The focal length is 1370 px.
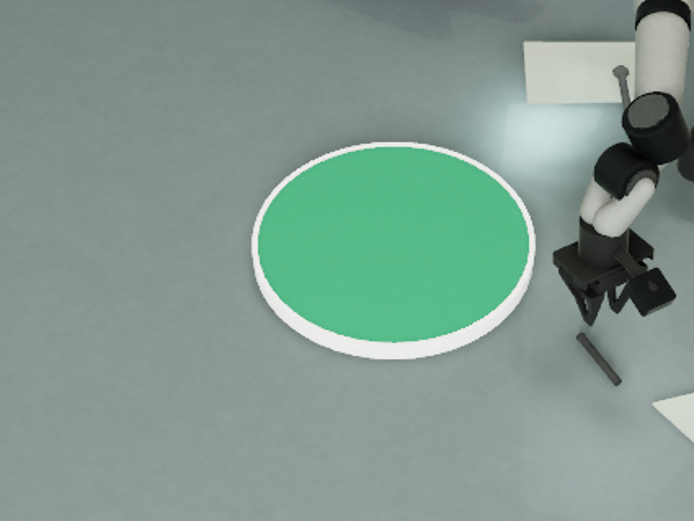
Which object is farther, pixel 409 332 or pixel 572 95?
pixel 572 95

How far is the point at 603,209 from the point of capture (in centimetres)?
152.1

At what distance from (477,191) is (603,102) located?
0.287 metres

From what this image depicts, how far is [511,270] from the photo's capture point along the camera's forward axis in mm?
1770

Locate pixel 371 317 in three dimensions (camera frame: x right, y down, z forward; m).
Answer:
(0.031, 0.072, 1.722)

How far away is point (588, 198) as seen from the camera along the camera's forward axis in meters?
1.540

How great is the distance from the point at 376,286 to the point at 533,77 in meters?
0.494

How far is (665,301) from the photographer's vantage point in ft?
4.917

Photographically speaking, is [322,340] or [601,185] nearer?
[601,185]

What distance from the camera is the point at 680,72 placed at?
60.07 inches

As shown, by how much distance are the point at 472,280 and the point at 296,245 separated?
23.8 cm

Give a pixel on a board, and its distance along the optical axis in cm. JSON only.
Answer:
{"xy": [562, 79], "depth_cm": 205.2}

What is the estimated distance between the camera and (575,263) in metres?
1.564

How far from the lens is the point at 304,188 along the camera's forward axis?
74.14 inches

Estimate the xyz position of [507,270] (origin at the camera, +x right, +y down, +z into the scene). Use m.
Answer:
(0.207, 0.013, 1.770)

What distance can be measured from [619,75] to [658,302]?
24.85 inches

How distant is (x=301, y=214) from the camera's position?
1849 mm

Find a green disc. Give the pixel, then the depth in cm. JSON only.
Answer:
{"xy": [351, 249], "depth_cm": 180.3}

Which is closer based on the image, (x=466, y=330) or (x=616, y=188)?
(x=616, y=188)
